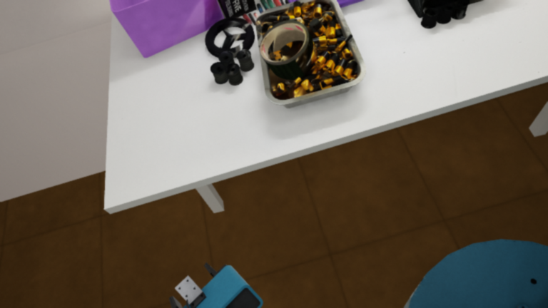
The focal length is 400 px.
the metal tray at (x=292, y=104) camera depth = 740 mm.
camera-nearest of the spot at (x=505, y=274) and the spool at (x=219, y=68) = The spool at (x=219, y=68).
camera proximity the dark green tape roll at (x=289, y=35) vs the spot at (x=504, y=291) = The dark green tape roll at (x=289, y=35).
